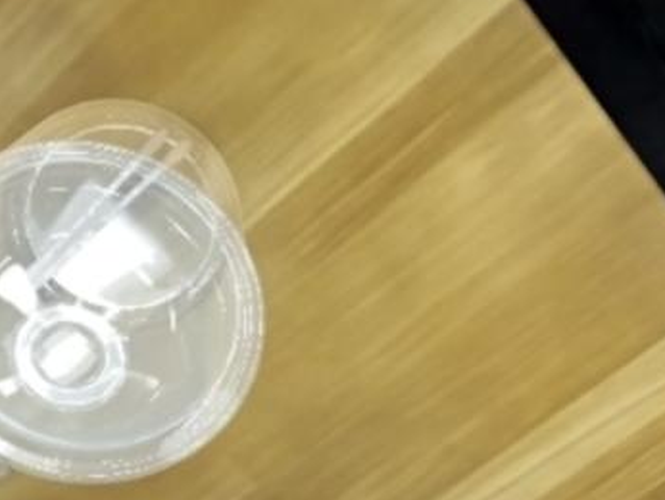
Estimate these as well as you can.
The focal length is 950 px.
- Estimate the distance between the camera and the spot at column 300, row 193. Report lengths in millimeters.
= 334
- How much distance separates the camera from the spot at column 640, row 479 (millimeters)?
= 384
- How far back from the lens is the clear lid seen at column 143, row 274 (millimeters)?
= 221
- Of the spot at column 581, row 31 and the spot at column 506, row 68, which is a longer way from the camera?
= spot at column 581, row 31
- Depth to the spot at column 625, row 260, please. Report lengths in millimeters.
= 354
- Let me know the depth of the spot at column 302, row 277. Report lengths in millimeters.
= 344
- Compute the norm of the vector from the spot at column 581, row 31 to the clear lid seen at column 143, row 274. Report lengths in millimeters.
= 939
- What's the distance from my viewpoint to the spot at column 296, row 129 (millimeters)?
= 327
